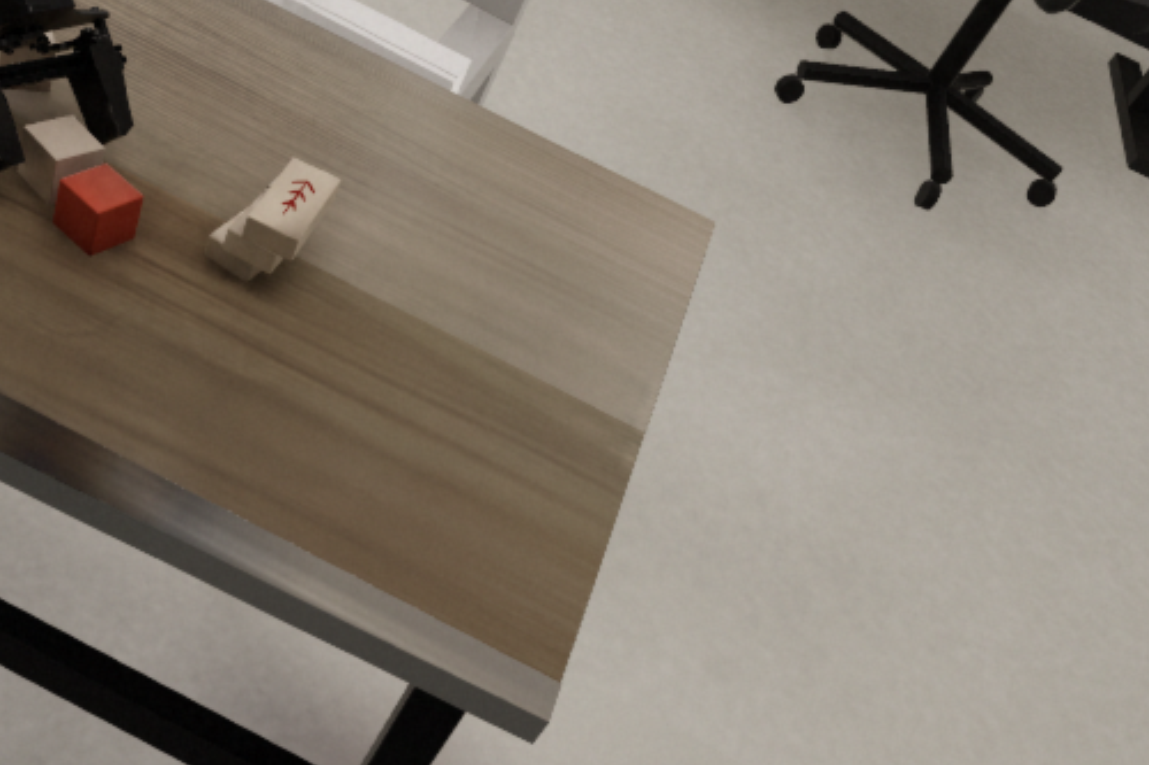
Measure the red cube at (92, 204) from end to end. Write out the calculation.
Real span ≈ 4.4 cm
Endpoints: (64, 178), (130, 239)
Apparent span = √((130 - 64)² + (239 - 178)²) = 90 px
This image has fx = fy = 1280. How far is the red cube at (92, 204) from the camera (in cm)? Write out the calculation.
Depth = focal length · real span / apparent span = 1280 · 4.4 / 90 = 62.6 cm
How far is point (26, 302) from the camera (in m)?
0.59
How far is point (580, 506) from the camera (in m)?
0.61
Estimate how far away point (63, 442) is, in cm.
53.1
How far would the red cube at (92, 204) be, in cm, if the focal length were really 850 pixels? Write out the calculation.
Depth = focal length · real span / apparent span = 850 · 4.4 / 90 = 41.6 cm
